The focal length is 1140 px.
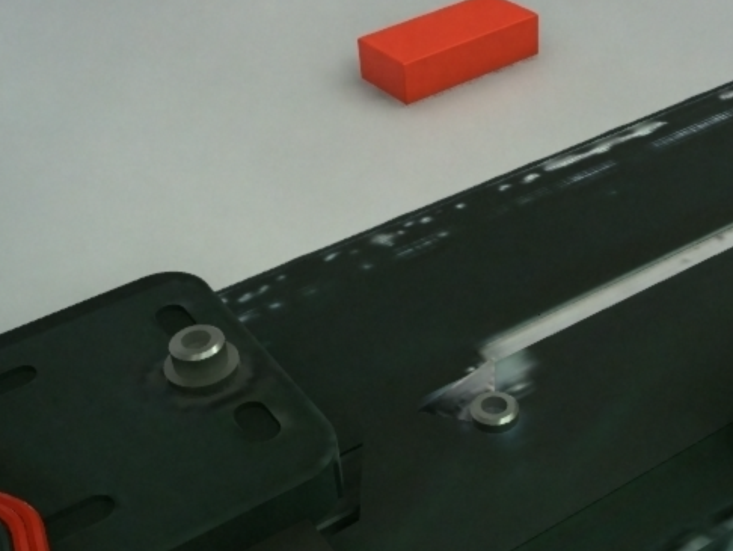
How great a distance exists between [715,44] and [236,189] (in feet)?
0.51

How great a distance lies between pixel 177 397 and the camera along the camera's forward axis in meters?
0.20

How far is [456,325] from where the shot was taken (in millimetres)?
244

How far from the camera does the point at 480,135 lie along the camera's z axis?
0.31 m

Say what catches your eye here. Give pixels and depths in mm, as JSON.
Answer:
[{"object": "red block", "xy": [414, 62], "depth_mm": 325}]

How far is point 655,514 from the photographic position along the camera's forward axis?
0.621 ft

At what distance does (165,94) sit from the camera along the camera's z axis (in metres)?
0.35

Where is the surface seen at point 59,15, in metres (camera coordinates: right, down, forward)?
(-0.111, -0.094, 0.414)

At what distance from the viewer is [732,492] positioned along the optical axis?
7.53 inches

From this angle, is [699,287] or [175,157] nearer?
[699,287]

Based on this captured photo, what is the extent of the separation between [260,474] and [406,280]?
86 millimetres

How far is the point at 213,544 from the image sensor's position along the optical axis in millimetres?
177

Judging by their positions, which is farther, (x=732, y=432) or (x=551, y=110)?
(x=551, y=110)

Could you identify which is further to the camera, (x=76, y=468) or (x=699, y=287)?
(x=699, y=287)

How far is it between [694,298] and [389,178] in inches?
3.72

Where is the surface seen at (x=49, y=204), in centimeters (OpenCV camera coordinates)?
(-8.5, -1.9, 30.5)

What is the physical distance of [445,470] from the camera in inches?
7.93

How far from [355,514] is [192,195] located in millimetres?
124
